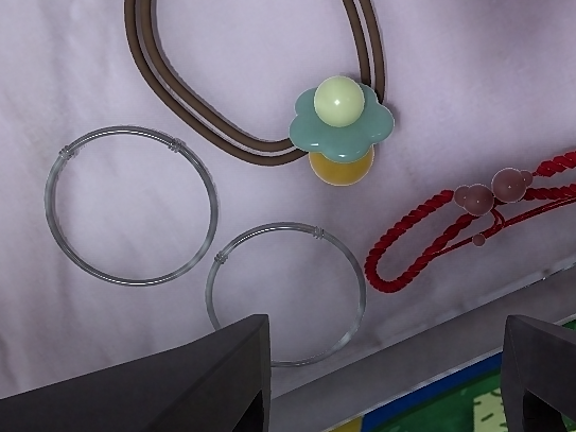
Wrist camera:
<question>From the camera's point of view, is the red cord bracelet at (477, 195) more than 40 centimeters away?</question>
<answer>no</answer>
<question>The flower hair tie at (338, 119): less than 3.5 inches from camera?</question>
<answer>no</answer>
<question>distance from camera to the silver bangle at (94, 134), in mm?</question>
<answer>Roughly 199 millimeters from the viewpoint.</answer>
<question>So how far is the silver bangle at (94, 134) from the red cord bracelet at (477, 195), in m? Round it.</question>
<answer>Just about 0.10 meters.</answer>
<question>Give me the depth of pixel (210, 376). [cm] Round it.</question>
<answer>Looks like 8 centimeters.</answer>
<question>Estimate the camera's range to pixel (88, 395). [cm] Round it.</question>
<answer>It's about 7 centimeters away.</answer>
